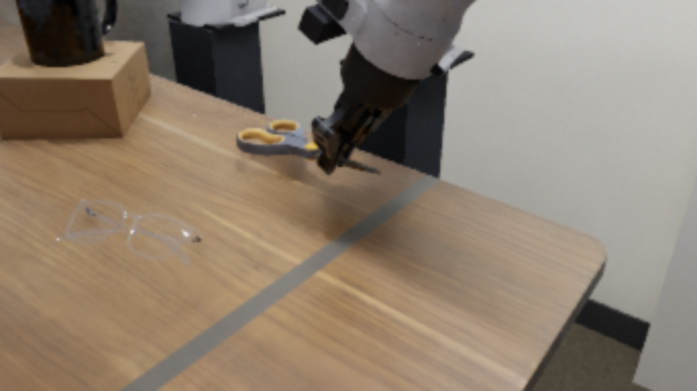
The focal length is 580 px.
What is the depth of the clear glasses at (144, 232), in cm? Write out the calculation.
Real size ≈ 12.9 cm
Endpoints: (71, 218), (198, 244)
Size in pixels = √((198 - 71)² + (244 - 218)²) = 130 px
Distance from the camera = focal length × real size / size in pixels = 580 × 12.9 / 130 = 57.6 cm
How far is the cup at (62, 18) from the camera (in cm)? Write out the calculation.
Real size ≈ 12.9 cm
Endpoints: (20, 18), (115, 18)
Size in pixels = 115 - 20 = 95 px
Distance from the camera = focal length × real size / size in pixels = 580 × 12.9 / 95 = 78.8 cm
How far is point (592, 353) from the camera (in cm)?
158.8
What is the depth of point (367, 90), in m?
0.54
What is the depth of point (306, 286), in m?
0.52
